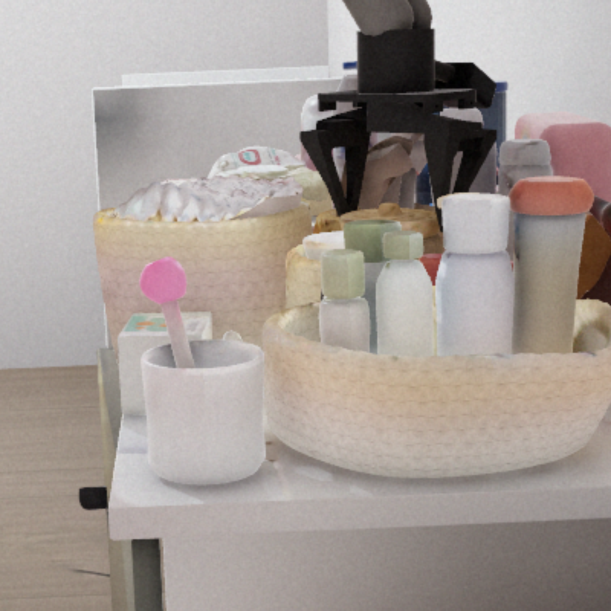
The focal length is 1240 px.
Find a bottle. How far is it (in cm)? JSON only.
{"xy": [344, 300], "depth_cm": 69.5}
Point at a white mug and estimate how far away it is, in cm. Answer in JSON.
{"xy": [208, 400], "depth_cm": 66.6}
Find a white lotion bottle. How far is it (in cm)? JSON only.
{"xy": [462, 275], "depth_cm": 69.2}
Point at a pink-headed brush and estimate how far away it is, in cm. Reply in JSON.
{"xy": [156, 275], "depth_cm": 71.9}
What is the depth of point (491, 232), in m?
0.687
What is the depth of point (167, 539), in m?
0.666
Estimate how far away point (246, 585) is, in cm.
67.2
